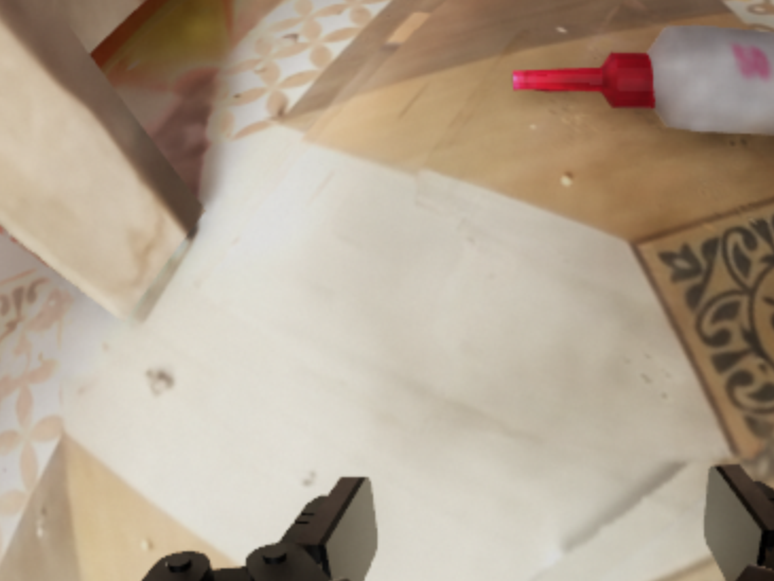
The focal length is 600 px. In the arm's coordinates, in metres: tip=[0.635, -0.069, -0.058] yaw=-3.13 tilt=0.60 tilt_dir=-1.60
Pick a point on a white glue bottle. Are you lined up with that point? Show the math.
White glue bottle: at (662, 77)
Spot straight below the gripper: (536, 514)
Gap right in the image: about 0.057 m
Gap up in the image: about 0.156 m
Image right, in the arm's axes = (cos(yaw), sin(yaw)) = (cos(-3.13), sin(-3.13)) = (-1.000, -0.012)
Image up, in the arm's axes = (-sin(yaw), cos(yaw)) = (0.012, -1.000)
Move = gap right * image right + gap up * image up = 0.057 * (-1.000, -0.012) + 0.156 * (0.012, -1.000) = (-0.055, -0.157) m
New position = tip + move = (0.635, -0.069) + (-0.055, -0.157) = (0.580, -0.226) m
Distance to move = sqrt((-0.055)^2 + (-0.157)^2) = 0.166 m
Lined up (within 0.02 m)? 0.166 >= 0.02, so no
